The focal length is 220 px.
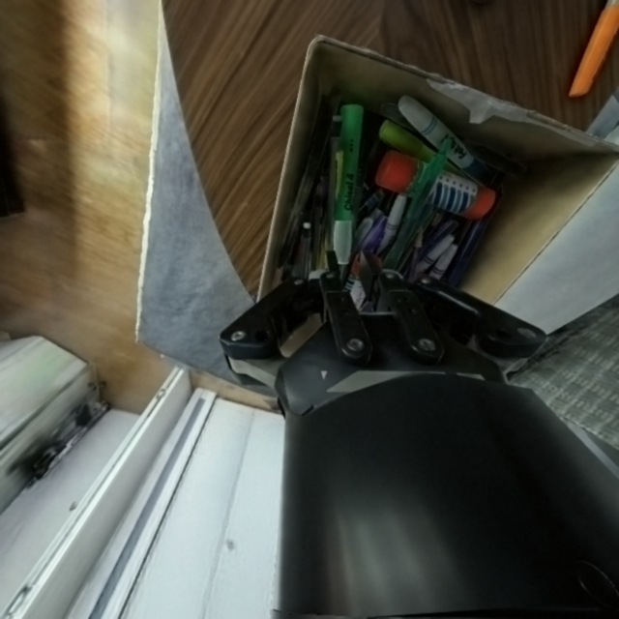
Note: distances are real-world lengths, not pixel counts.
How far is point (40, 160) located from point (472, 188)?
1.80 m

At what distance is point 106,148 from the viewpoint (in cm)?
102.3

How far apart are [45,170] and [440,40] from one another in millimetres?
1742

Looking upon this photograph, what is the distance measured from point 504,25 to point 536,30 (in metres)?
0.03

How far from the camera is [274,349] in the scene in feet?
0.29

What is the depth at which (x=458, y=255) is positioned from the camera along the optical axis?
0.22 metres

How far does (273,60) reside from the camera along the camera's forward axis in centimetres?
19.2

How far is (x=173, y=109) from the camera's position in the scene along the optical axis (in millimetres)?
589

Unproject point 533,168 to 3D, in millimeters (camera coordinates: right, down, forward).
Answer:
(191, -120, 186)

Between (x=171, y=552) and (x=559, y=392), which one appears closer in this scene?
(x=559, y=392)

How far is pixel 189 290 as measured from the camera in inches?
34.97

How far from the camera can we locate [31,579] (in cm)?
88.3

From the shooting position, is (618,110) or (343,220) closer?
(343,220)

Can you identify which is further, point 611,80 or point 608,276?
point 608,276

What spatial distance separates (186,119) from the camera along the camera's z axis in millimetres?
216

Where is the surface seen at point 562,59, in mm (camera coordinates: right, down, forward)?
(213, -211, 184)

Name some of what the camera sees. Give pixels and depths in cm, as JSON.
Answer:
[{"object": "marker", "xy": [419, 116], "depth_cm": 14.2}, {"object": "writing implement", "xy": [329, 242], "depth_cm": 21.9}, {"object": "glue stick", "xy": [467, 192], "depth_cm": 18.2}]

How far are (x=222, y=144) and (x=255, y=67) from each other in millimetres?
69
